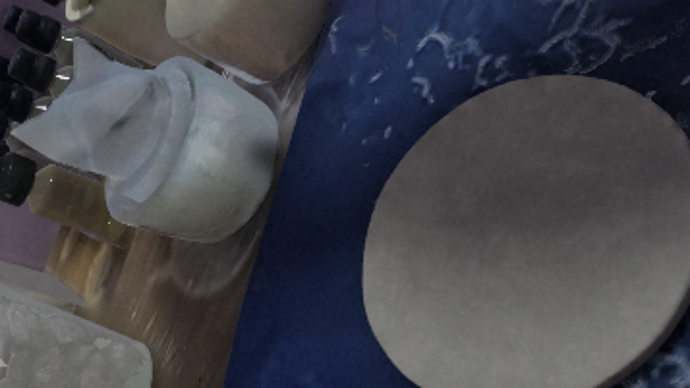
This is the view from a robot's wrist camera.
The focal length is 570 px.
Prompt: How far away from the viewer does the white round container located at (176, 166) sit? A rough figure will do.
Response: 24 cm

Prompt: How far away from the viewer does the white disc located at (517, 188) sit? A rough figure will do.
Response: 17 cm

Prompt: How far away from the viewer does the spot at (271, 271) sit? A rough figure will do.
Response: 25 cm

